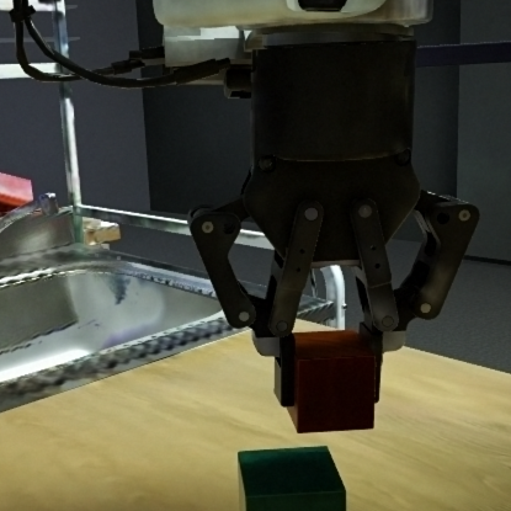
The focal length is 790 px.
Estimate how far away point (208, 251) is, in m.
0.37
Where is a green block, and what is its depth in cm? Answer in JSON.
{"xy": [298, 495], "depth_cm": 39.1}
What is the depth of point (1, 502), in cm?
49.8
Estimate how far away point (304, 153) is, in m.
0.34
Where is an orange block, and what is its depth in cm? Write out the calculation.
Position in the image: (347, 406)
Edge pixels: (331, 331), (331, 430)
Apparent size = 430 − 331 = 99 px
Actual size ≈ 5.3 cm
Depth = focal length × actual size ÷ apparent size = 790 × 5.3 ÷ 99 = 42.3 cm
